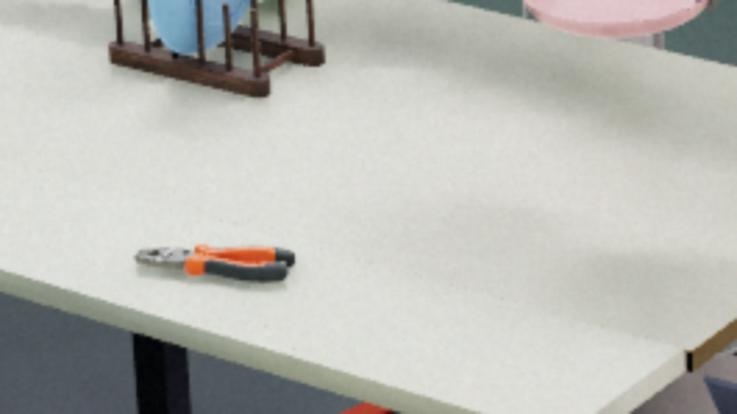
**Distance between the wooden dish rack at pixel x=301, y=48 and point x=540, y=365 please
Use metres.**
0.78 m

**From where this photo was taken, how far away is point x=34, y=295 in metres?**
3.89 m

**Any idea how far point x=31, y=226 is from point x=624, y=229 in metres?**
0.59 m

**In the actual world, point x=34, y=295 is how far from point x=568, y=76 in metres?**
0.71 m

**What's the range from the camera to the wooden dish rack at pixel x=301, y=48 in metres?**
4.34 m

